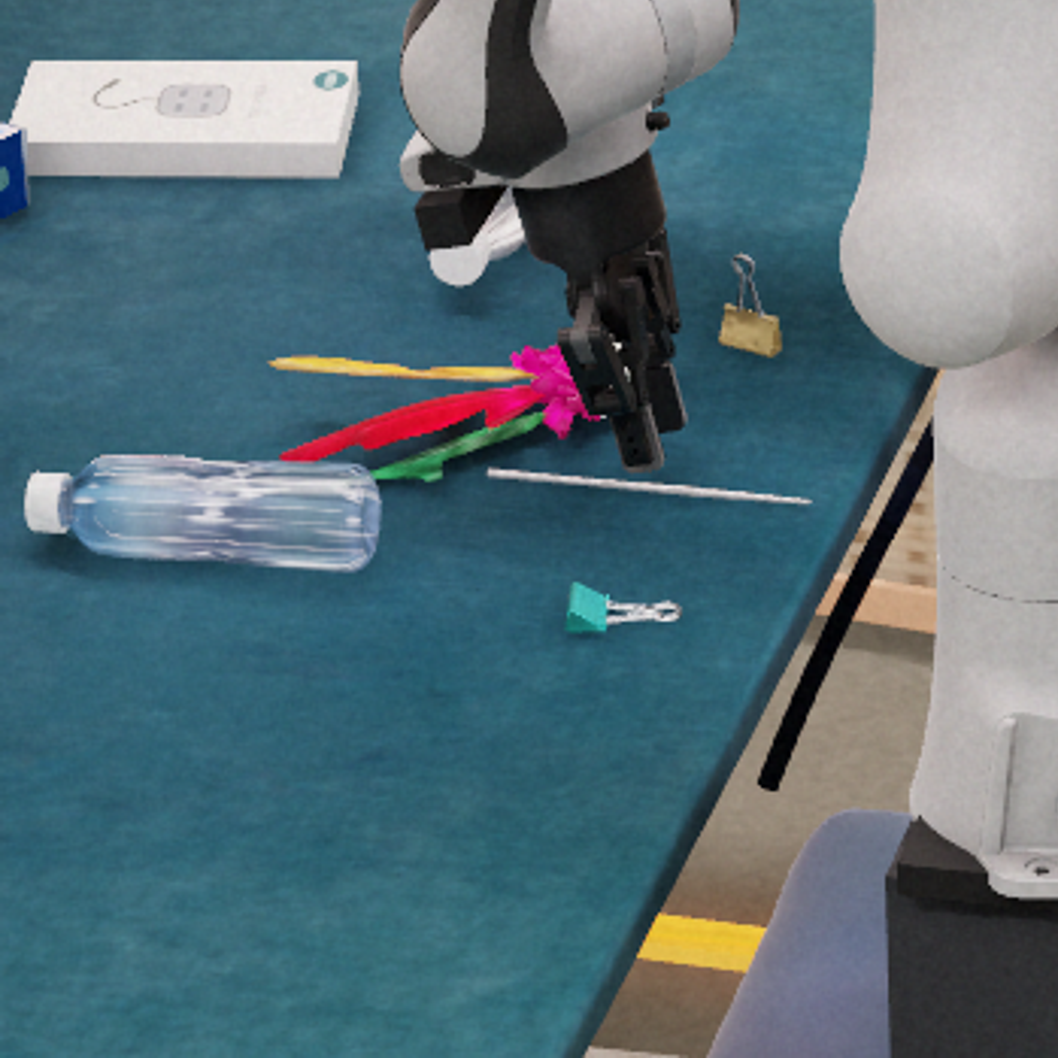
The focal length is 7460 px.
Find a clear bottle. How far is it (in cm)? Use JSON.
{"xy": [213, 498], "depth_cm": 386.0}
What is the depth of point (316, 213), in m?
4.256
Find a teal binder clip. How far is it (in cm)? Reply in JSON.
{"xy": [583, 601], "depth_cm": 383.1}
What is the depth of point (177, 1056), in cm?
347.5
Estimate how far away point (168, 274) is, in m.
4.191
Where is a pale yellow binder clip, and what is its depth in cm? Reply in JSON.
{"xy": [753, 331], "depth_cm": 409.0}
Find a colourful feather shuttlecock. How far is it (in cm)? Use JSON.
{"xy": [504, 404], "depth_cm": 399.9}
